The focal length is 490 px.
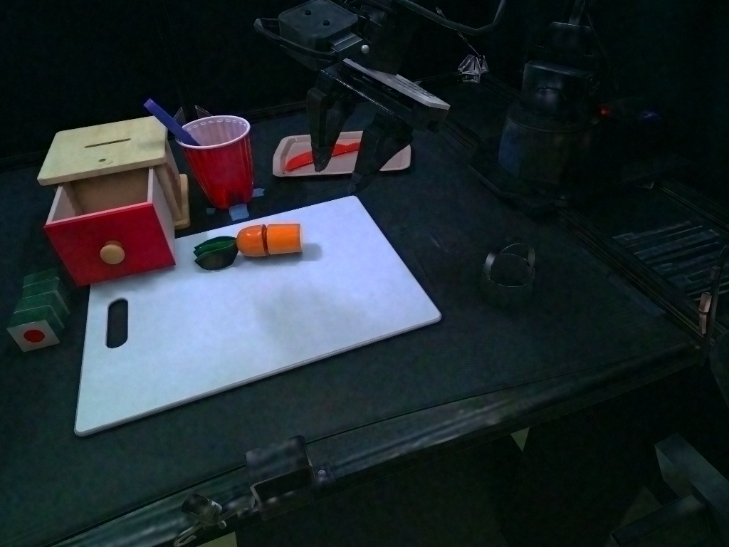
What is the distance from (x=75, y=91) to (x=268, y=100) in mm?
331

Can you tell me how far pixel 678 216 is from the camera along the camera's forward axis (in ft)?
2.123

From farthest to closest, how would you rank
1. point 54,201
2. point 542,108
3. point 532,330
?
point 542,108 > point 54,201 > point 532,330

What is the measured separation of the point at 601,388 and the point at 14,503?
0.510 meters

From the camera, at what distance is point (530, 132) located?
2.096 ft

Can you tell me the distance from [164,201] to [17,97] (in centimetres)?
41.3

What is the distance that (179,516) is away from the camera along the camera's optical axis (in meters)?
0.382

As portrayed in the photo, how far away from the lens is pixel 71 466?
0.419m

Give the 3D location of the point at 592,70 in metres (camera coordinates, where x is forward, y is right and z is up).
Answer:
(0.610, 0.283, 0.251)

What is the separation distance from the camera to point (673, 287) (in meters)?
0.517

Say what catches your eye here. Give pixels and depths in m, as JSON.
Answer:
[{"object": "red cup", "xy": [221, 180], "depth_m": 0.675}, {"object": "wooden box", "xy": [107, 194], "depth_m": 0.653}, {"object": "round metal cookie cutter", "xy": [488, 288], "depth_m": 0.527}, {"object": "blue utensil", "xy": [153, 109], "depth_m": 0.620}, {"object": "orange toy carrot", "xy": [223, 248], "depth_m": 0.596}]

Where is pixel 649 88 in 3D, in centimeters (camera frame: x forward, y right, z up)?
(76.5, 44.4, 28.8)

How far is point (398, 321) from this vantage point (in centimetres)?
51.9

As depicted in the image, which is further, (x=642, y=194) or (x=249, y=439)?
(x=642, y=194)

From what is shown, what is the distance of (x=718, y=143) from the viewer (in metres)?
0.676

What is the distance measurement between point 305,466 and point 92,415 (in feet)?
0.744

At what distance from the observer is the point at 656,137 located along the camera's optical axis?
0.703 metres

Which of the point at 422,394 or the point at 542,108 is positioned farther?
the point at 542,108
